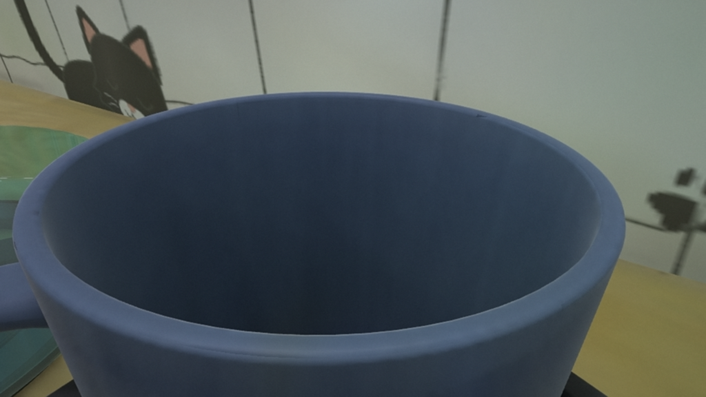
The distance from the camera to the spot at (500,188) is 10.1 centimetres.
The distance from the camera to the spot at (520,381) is 4.8 centimetres.
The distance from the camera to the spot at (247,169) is 11.6 centimetres.
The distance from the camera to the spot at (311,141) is 11.9 centimetres.
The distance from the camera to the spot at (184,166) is 10.4 centimetres.
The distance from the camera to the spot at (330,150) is 12.0 centimetres.
